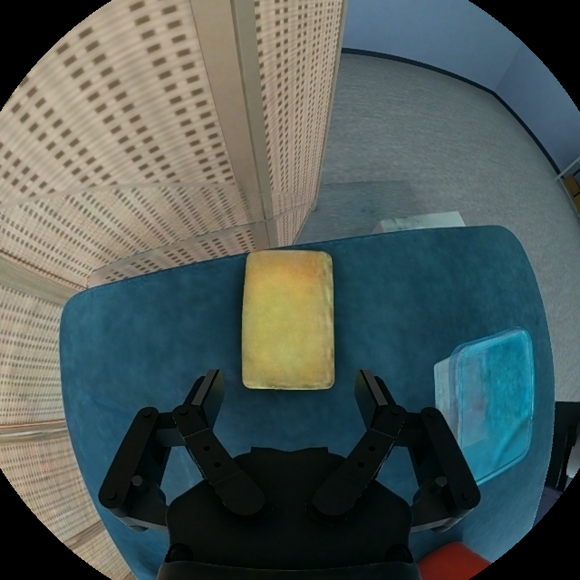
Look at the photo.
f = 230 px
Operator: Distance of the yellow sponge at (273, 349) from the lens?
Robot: 16.7 cm
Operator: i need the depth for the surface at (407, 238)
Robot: 22.9 cm
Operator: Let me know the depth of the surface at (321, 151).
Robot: 68.9 cm
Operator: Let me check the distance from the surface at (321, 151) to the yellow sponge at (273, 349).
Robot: 73.7 cm
